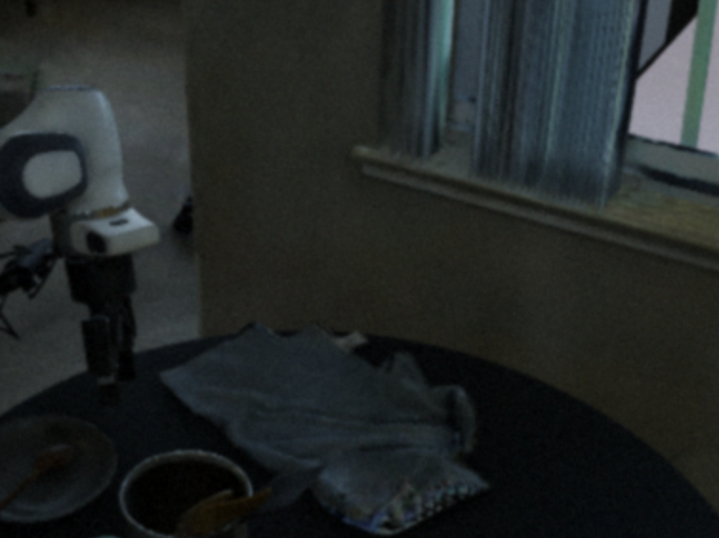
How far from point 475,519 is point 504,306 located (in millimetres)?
631

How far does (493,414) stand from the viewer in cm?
185.3

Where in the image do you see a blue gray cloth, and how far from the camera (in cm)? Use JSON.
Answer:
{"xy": [384, 475], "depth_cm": 171.6}

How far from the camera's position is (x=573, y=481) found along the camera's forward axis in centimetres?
174.6

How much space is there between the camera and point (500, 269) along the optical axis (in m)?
2.22

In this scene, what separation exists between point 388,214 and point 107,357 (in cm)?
94.1

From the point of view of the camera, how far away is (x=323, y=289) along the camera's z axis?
2432 millimetres

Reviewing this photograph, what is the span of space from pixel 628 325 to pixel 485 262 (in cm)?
24.7

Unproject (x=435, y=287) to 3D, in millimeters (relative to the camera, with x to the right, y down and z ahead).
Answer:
(128, 31, 2303)

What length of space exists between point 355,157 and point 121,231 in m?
0.88

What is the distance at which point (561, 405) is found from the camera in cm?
187.5

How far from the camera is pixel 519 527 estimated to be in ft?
5.48

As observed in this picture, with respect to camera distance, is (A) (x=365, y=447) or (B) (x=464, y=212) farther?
(B) (x=464, y=212)

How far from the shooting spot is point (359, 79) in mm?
2175

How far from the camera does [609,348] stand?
219.0 centimetres

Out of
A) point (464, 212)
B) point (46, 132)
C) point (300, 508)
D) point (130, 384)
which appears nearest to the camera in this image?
point (46, 132)

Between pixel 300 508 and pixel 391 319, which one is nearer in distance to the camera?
pixel 300 508

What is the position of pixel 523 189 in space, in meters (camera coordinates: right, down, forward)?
(0.252, -0.122, 2.117)
